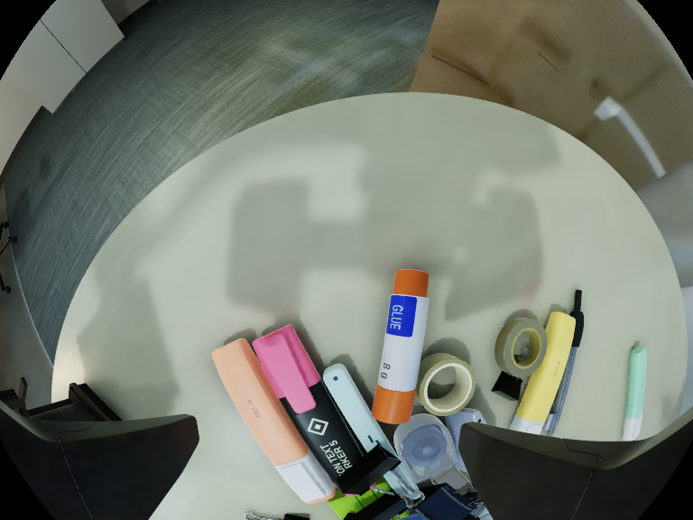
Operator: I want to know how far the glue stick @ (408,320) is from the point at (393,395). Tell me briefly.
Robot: Approximately 3.9 centimetres.
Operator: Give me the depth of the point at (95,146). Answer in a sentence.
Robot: The camera is 97.7 centimetres from the point at (95,146).
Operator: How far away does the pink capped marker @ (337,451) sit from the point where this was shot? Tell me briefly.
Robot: 12.0 centimetres, roughly.
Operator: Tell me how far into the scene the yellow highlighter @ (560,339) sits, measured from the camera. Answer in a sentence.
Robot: It's about 13.1 centimetres away.
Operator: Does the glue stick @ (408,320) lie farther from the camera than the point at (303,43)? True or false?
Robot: false
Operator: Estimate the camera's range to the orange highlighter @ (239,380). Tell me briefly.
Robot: 12.3 centimetres, roughly.
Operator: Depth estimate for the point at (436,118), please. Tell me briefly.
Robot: 16.8 centimetres from the camera.
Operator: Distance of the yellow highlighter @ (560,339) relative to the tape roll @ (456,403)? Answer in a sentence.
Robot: They're about 8.5 centimetres apart.
